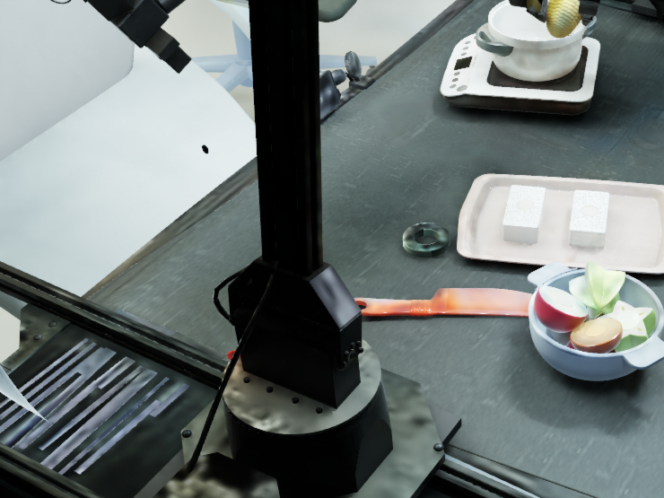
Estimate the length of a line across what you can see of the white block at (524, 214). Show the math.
True size ≈ 4.1 cm
Edge pixels: (505, 210), (542, 218)
Apparent size = √((542 − 505)² + (218 − 210)²) = 38 px
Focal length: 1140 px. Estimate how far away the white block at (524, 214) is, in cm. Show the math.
Distance = focal length × true size ÷ apparent size = 1140 × 4.1 ÷ 38 = 123.0 cm
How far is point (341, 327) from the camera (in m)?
0.808
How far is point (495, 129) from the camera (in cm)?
132.7
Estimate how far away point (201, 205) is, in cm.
122.9
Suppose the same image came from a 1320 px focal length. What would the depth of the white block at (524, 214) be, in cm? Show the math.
Distance = focal length × true size ÷ apparent size = 1320 × 4.1 ÷ 38 = 142.4 cm
